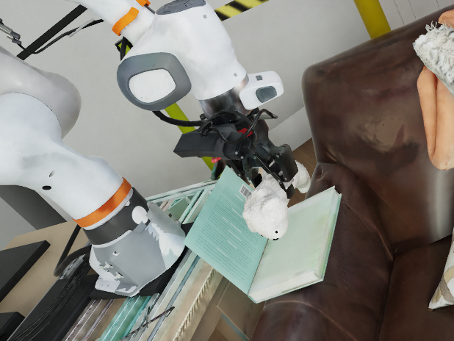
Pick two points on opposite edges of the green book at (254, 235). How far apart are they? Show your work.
Real span ≈ 25.4 cm
Endpoints: (194, 223), (329, 252)
Apparent span = √((329 − 194)² + (252 − 223)²) = 138 px
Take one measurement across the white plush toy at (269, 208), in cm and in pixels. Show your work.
Real span ≈ 8.7 cm
Endpoints: (256, 232), (282, 188)
Apparent span = √((282 − 256)² + (232 − 188)²) = 51 px
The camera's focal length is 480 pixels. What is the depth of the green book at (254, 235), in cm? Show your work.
Distance from the camera = focal length × real span / apparent span = 480 × 25.4 / 138 = 88.3 cm
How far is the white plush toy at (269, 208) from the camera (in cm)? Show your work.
Distance from the camera = focal length × real span / apparent span = 480 × 8.7 / 51 = 81.9 cm
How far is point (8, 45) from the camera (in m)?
2.152
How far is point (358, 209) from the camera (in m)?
1.046
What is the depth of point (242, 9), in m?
1.591
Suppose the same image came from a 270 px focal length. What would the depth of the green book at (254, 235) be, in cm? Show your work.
Distance from the camera = focal length × real span / apparent span = 270 × 25.4 / 138 = 49.7 cm
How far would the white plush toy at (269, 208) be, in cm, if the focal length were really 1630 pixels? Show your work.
Distance from the camera = focal length × real span / apparent span = 1630 × 8.7 / 51 = 278.1 cm
